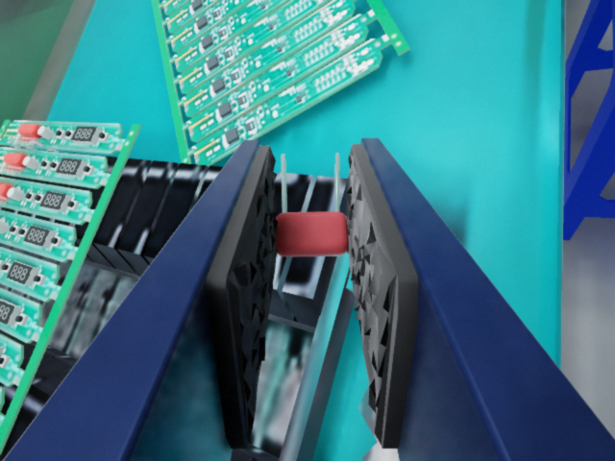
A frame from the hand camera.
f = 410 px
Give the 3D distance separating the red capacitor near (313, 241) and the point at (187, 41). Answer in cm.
around 19.1 centimetres
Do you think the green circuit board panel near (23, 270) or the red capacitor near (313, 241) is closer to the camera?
the red capacitor
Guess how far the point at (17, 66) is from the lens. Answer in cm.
around 34.2 centimetres
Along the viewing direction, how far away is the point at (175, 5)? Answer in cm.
around 24.9 centimetres
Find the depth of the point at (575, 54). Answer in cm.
around 70.0 centimetres
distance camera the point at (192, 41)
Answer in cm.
around 23.1 centimetres
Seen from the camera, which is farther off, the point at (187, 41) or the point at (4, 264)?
the point at (187, 41)
